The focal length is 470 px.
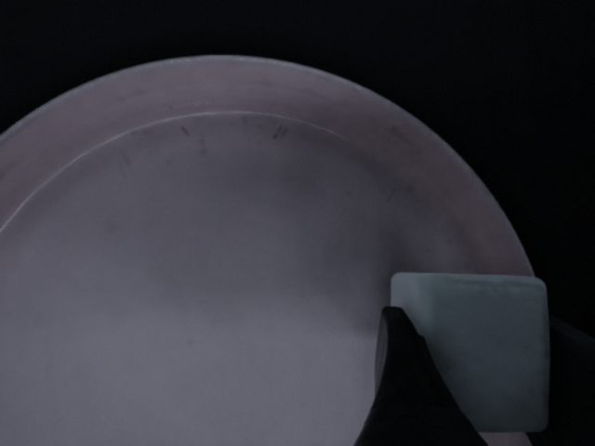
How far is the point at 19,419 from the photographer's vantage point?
141mm

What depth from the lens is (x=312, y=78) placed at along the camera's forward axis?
0.136 meters

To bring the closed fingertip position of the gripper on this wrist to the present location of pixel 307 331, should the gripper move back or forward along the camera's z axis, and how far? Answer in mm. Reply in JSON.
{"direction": "forward", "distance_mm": 27}

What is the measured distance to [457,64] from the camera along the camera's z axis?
16.0cm

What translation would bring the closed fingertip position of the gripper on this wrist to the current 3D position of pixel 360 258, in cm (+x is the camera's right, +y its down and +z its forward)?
(-1.9, -1.9, 3.0)

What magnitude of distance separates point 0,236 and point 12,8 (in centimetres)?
7.6

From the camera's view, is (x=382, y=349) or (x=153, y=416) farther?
(x=153, y=416)

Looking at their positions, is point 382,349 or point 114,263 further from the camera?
point 114,263

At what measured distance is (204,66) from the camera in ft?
0.444

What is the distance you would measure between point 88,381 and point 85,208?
0.053m

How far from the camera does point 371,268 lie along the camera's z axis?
0.149m

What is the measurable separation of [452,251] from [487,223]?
0.016 m

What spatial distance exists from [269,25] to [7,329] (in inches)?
5.03

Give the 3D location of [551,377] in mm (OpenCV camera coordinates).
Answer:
(56, 34, 102)

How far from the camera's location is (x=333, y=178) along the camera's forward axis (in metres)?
0.151

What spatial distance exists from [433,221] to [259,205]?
0.056m

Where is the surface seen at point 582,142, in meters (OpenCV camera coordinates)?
(0.097, -0.027, 0.159)

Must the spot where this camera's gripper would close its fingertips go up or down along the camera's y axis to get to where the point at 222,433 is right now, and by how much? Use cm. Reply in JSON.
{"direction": "down", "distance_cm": 3.4}

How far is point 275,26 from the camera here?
0.158m

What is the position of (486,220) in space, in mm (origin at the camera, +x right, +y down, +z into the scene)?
(56, -1, 138)

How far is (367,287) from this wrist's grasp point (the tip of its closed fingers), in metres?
0.035

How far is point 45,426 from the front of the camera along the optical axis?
0.141m

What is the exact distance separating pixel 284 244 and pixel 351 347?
0.039 meters

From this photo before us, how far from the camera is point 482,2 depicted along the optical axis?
0.162 m

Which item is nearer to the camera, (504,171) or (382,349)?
(382,349)
